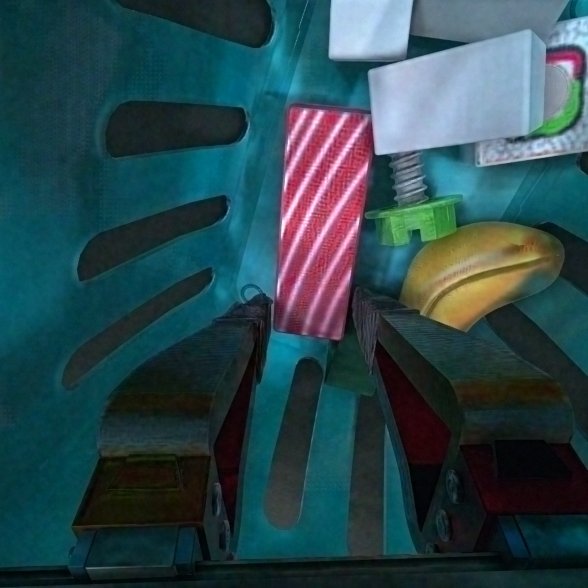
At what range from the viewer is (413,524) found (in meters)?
0.10

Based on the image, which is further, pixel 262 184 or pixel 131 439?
pixel 262 184

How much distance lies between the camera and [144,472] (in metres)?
0.07

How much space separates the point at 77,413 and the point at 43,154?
0.08 m

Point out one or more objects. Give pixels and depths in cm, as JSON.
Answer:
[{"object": "screw", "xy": [443, 217], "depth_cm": 14.2}]

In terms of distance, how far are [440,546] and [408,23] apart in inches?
4.86

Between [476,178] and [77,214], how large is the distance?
13.7 cm

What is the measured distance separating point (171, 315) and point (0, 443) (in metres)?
0.07

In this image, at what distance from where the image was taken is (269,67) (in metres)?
0.14

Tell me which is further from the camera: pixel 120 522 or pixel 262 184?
pixel 262 184

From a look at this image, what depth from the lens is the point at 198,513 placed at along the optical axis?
64 mm

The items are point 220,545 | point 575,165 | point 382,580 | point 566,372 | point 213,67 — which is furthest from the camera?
point 566,372

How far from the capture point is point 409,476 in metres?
0.10

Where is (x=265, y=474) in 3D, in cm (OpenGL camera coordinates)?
(-1.0, -6.6, -15.2)

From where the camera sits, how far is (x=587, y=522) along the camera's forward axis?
0.06 m

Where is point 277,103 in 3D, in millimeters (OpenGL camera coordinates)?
(-6, 70, -154)

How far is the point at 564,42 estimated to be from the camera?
0.12 metres

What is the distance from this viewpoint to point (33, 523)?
11.2 cm
